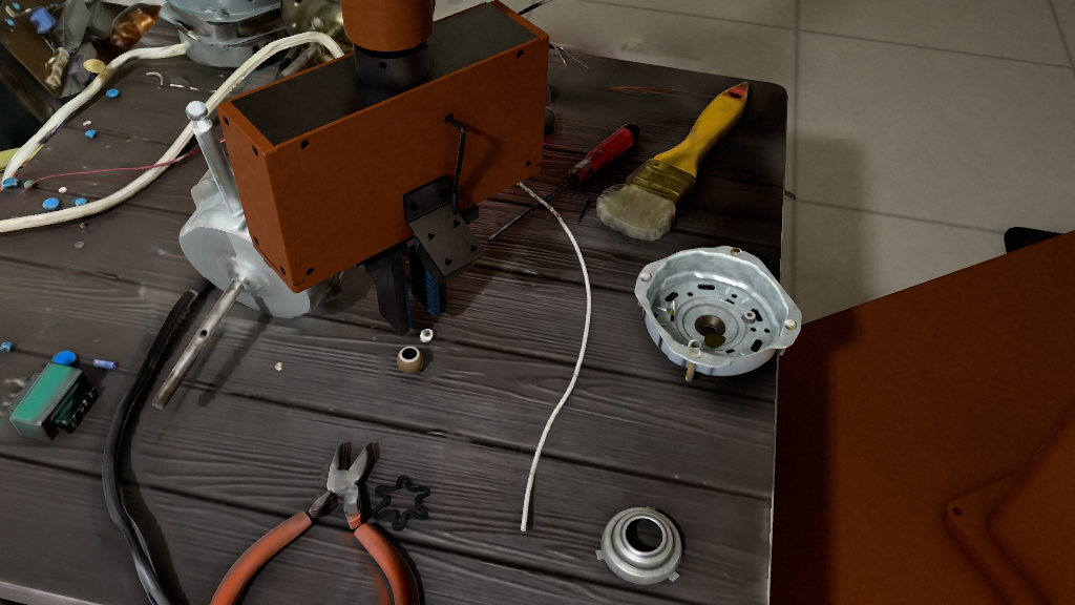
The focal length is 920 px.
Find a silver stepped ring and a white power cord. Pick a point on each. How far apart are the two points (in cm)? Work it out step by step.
Silver stepped ring: pixel (654, 566), depth ≈ 46.0 cm
White power cord: pixel (57, 218), depth ≈ 60.8 cm
Gap in the image plane ≈ 42.2 cm
Depth gap = 60.8 − 46.0 = 14.8 cm
Straight-line distance = √(gap in the image plane² + depth gap²) = √(42.2² + 14.8²) = 44.7 cm
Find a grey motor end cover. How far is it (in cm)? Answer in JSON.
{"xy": [760, 283], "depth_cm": 58.1}
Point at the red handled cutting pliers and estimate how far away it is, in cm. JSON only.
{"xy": [350, 479], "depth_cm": 48.8}
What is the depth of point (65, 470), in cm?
49.4
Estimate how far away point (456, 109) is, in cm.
44.3
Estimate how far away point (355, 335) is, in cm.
56.6
